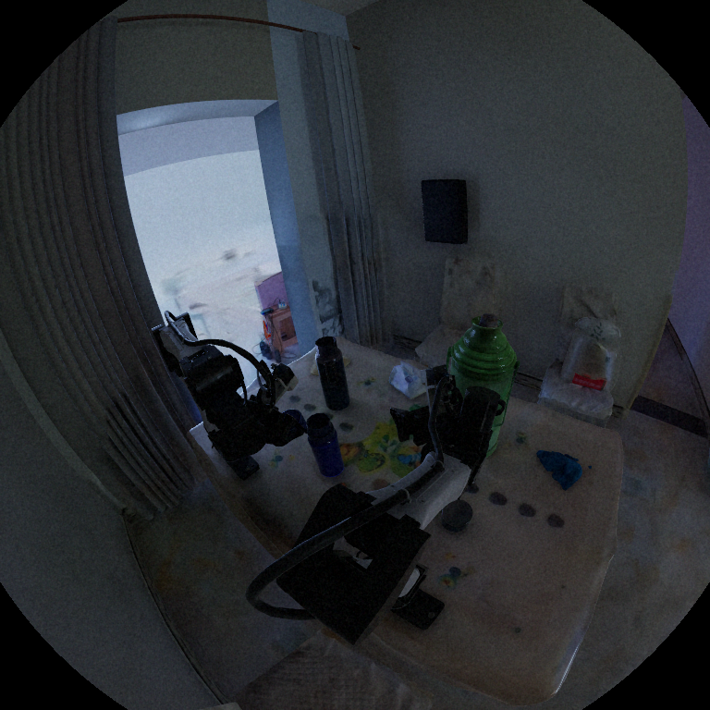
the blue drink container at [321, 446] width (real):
7cm
